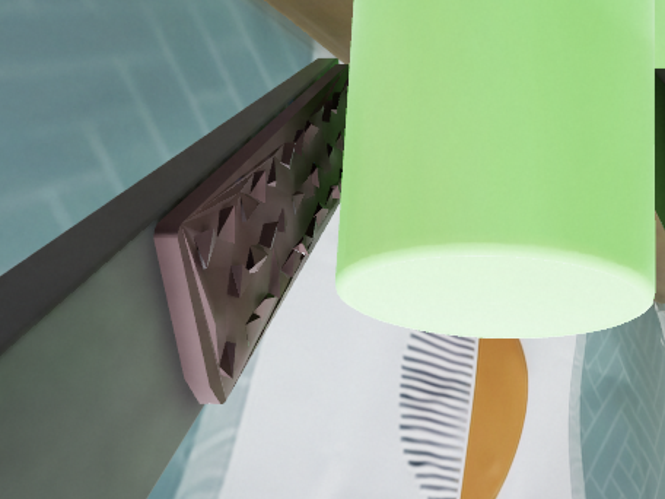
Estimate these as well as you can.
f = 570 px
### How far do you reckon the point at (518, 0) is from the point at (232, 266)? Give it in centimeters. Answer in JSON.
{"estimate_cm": 4.5}

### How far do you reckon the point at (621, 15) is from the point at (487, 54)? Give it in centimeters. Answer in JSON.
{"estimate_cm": 2.2}

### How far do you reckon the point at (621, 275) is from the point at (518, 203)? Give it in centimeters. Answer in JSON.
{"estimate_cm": 1.5}

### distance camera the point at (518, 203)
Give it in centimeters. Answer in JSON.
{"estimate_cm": 5.8}

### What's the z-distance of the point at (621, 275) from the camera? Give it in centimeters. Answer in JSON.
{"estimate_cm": 5.9}

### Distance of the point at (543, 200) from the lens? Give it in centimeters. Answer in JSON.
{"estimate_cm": 5.8}

